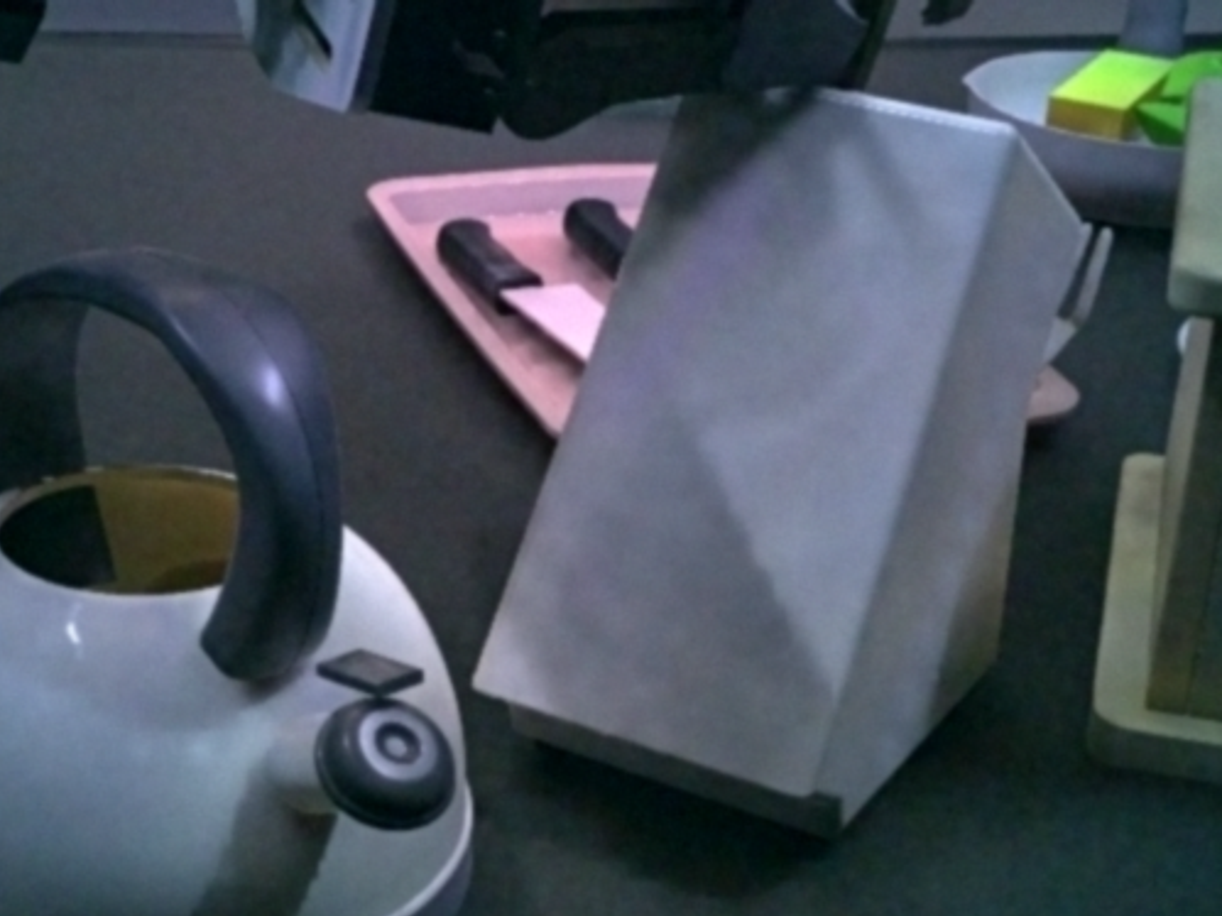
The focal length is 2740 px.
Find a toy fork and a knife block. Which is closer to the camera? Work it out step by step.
Toy fork: at (1078, 317), depth ≈ 59.2 cm
Knife block: at (748, 520), depth ≈ 53.0 cm
Depths: 53.0 < 59.2
Closer: knife block
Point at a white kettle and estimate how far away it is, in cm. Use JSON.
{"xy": [282, 760], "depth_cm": 45.9}
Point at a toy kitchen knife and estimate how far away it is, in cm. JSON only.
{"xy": [574, 319], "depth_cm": 76.7}
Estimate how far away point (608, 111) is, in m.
0.987
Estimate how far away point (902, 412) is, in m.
0.523
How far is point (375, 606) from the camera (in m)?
0.494
